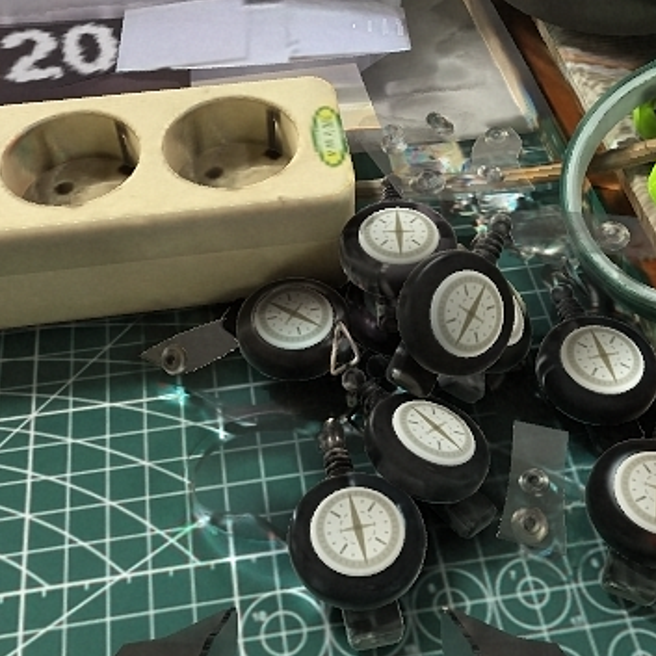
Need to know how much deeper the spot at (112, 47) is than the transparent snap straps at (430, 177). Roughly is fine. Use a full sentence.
The extra depth of the spot at (112, 47) over the transparent snap straps at (430, 177) is 5 cm.
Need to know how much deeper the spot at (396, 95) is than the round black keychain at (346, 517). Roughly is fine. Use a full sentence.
The extra depth of the spot at (396, 95) over the round black keychain at (346, 517) is 12 cm.
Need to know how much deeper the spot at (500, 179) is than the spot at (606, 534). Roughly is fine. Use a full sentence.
The extra depth of the spot at (500, 179) over the spot at (606, 534) is 3 cm.
